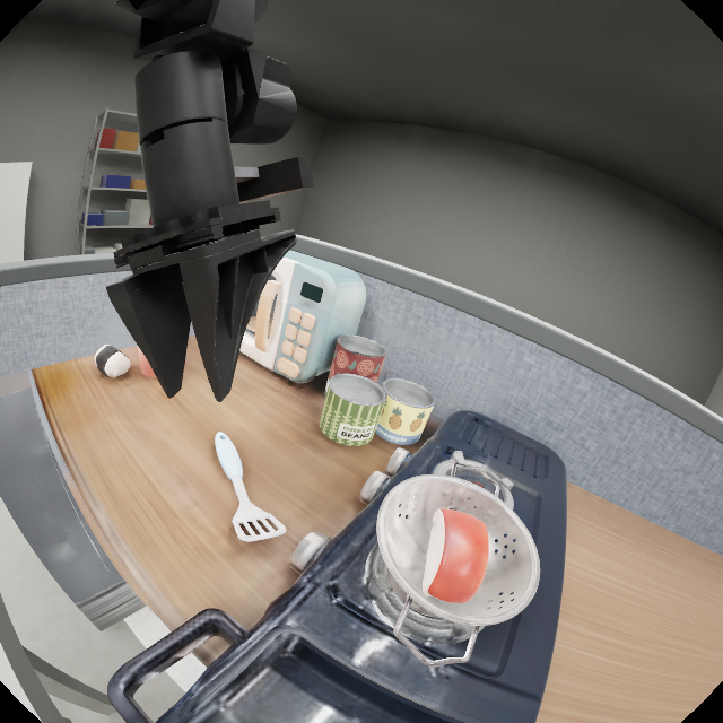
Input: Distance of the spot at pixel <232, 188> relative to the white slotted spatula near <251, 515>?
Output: ~8.8 inches
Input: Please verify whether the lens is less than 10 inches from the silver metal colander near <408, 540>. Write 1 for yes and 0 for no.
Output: 1
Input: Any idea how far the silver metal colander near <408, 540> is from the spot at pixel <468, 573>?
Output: ~1.8 inches
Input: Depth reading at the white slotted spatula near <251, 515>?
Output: ~8.7 inches
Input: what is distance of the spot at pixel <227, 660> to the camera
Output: ~3.8 inches
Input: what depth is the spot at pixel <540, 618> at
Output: ~5.6 inches
